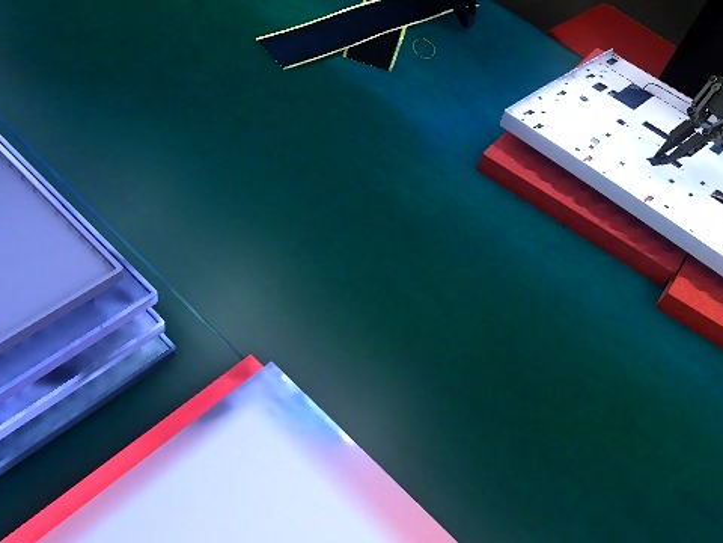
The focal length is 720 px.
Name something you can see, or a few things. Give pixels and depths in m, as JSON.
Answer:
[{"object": "dark strip", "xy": [306, 46], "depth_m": 1.163}, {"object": "black strip", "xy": [383, 59], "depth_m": 1.183}]

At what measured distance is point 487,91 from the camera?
118.4 cm

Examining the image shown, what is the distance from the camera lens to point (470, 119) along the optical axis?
3.709ft

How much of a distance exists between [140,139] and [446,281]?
45.8cm

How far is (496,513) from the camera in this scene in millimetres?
743

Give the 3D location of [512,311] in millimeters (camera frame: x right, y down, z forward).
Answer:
(190, 50, 910)

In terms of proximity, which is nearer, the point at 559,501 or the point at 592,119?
the point at 559,501

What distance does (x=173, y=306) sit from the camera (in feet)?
2.701

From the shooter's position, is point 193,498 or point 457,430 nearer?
point 193,498

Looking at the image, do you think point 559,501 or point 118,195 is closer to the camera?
point 559,501

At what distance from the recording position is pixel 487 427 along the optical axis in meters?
0.802

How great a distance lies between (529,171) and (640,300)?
23.3 centimetres

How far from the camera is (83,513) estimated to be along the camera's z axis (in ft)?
2.057

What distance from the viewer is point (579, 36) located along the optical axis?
1.927 meters

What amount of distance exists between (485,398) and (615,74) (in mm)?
635

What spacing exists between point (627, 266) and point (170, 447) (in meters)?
0.654

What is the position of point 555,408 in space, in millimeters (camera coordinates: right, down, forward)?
(222, 157, 834)

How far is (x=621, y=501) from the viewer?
30.60 inches
